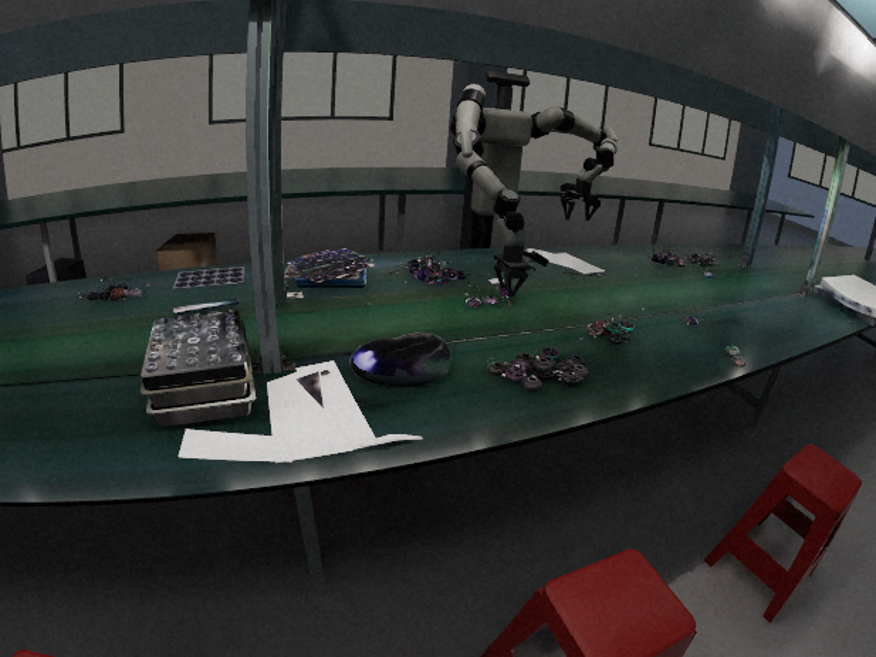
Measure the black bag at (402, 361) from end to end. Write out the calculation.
Actual size ≈ 20.9 cm
Endpoints: (352, 370), (451, 353)
Size in the image = √((451 − 352)² + (370 − 353)²) = 100 px
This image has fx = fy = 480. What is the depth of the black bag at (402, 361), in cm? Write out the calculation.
Depth = focal length × actual size / size in the image = 480 × 20.9 / 100 = 100.3 cm
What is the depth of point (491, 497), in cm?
161.8
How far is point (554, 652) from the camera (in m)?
1.052
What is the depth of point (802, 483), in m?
1.033
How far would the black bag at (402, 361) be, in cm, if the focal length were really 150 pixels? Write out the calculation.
Depth = focal length × actual size / size in the image = 150 × 20.9 / 100 = 31.4 cm
